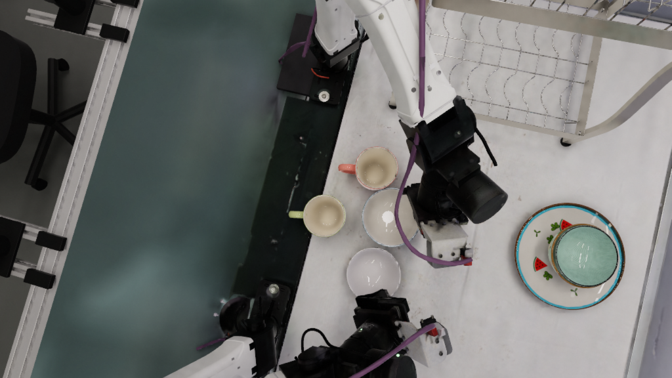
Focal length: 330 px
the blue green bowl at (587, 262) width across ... 0.118 meters
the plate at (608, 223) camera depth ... 0.666 meters
